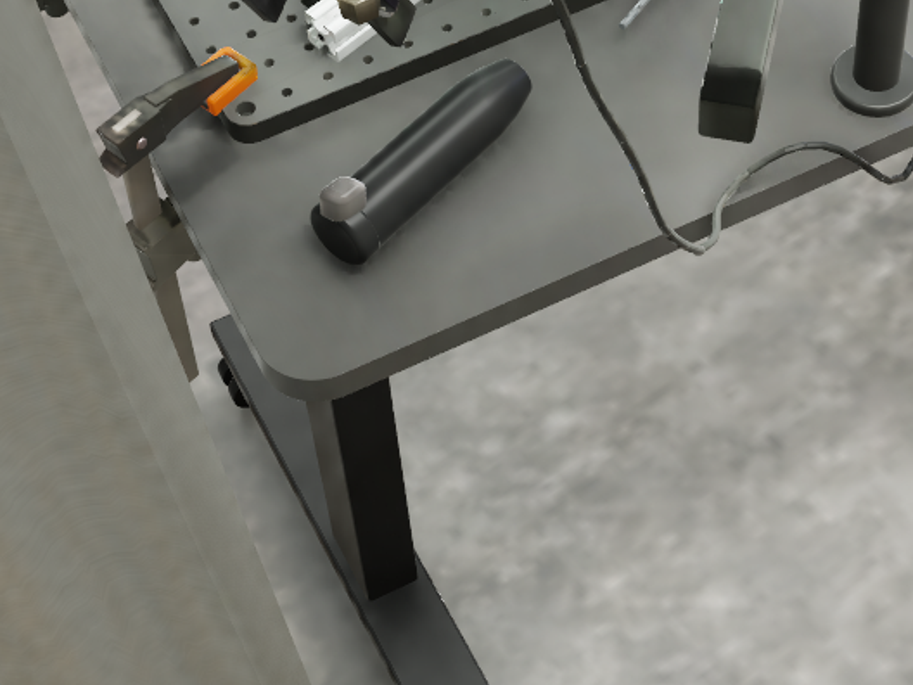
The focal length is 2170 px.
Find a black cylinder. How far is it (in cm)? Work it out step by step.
Position in the image: (336, 220)
Edge pixels: (323, 244), (517, 64)
Size in pixels = √((517 - 323)² + (244 - 64)²) = 265 px
Real size ≈ 15.2 cm
Distance from the camera = focal length × real size / size in pixels = 2170 × 15.2 / 265 = 124.5 cm
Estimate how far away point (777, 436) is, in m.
2.118
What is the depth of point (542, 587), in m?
2.020
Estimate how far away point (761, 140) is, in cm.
122.2
